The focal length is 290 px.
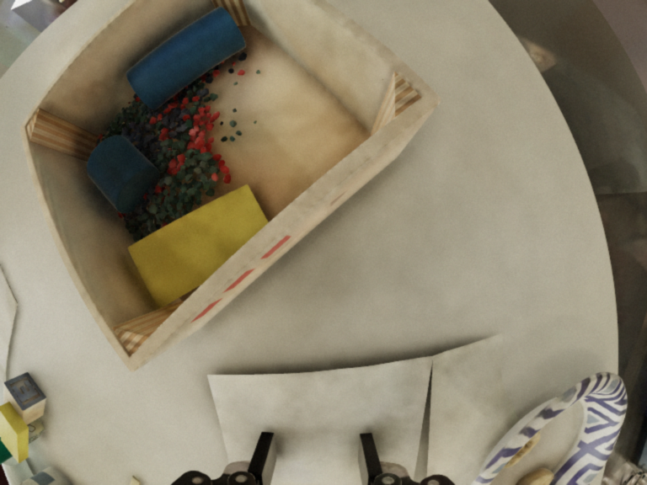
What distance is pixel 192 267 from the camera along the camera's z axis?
4.42 inches

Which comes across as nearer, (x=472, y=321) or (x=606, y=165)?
(x=472, y=321)

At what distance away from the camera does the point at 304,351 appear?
0.137 m

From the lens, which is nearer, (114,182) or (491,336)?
(114,182)

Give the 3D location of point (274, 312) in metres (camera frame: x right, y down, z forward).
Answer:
(-0.024, 0.034, 0.137)

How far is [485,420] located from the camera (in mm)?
133

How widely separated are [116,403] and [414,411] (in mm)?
188

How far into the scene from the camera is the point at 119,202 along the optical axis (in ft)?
0.361

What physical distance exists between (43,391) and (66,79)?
240 mm

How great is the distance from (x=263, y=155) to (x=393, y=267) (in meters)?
0.082

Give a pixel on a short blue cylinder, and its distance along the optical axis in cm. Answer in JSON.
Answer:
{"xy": [116, 160], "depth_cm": 10.6}

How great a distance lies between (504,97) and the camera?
137 mm

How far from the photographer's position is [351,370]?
0.422 feet

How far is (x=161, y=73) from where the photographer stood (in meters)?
0.108

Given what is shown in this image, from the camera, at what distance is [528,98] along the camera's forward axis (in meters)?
0.137

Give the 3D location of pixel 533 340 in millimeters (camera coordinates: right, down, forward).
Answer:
(127, 59, 136)

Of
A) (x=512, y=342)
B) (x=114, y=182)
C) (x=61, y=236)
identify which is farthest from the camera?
(x=512, y=342)

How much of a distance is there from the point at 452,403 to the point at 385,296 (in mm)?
76

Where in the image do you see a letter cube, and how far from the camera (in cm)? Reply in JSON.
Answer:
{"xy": [37, 397], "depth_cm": 12.8}
